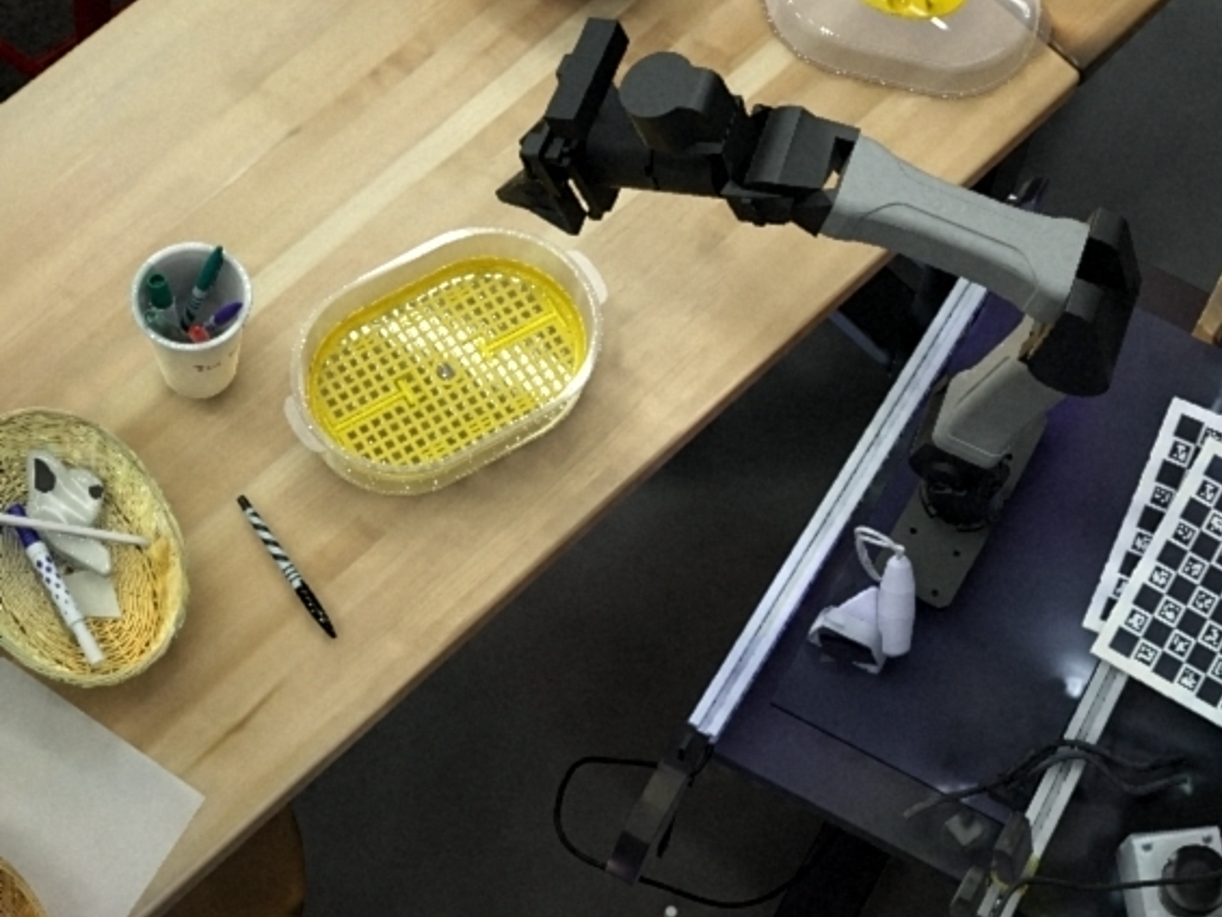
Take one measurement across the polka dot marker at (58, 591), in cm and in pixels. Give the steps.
Actual size ≈ 10.9 cm
Edges: (34, 545), (98, 665)
Apparent size = √((98 - 34)² + (665 - 545)²) = 136 px
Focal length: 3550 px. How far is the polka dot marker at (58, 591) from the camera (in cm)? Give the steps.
Distance from the camera = focal length · actual size / apparent size = 3550 · 10.9 / 136 = 284.5 cm
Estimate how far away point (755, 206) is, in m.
2.526
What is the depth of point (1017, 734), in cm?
287.7
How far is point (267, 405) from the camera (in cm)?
282.7
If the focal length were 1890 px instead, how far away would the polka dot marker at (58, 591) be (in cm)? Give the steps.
Distance from the camera = focal length · actual size / apparent size = 1890 · 10.9 / 136 = 151.5 cm
